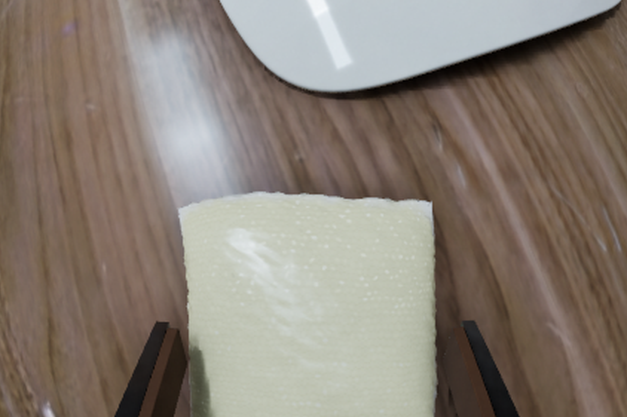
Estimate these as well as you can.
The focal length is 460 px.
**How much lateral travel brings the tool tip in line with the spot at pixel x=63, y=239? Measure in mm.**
It comes to 91 mm left.

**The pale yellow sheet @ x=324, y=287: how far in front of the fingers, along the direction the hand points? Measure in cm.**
Approximately 1.3 cm.

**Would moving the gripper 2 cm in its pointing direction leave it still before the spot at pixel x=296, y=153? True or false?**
True

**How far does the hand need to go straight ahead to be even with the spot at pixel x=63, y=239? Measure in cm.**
Approximately 3.7 cm.

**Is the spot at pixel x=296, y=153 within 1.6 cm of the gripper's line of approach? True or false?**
False

